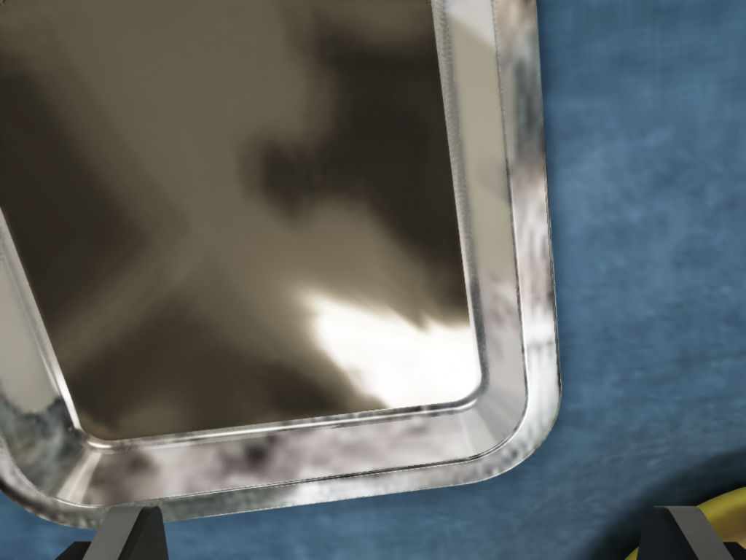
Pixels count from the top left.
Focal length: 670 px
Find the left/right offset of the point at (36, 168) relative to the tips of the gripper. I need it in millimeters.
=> Left: 101 millimeters.
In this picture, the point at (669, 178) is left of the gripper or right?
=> Right.
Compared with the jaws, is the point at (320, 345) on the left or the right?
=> Left.
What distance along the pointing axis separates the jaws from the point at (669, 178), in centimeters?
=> ~9.9 centimeters.
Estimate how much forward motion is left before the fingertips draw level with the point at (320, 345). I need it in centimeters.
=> ~9.8 centimeters.
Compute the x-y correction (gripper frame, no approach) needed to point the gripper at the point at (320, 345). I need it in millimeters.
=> Left: 21 millimeters; down: 16 millimeters.
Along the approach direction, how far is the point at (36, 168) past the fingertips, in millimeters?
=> ~99 millimeters.
